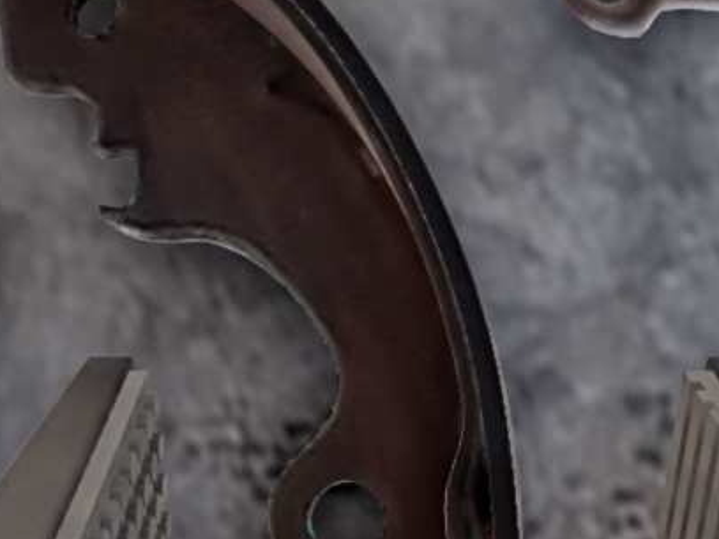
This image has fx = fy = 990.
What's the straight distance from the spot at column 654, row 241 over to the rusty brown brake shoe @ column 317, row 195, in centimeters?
About 5.4 cm.

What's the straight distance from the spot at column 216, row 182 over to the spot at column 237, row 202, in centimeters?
About 0.5 cm.

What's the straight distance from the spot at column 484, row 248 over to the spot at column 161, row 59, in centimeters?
About 5.8 cm.

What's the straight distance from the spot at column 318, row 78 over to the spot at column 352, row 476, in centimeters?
About 5.7 cm.

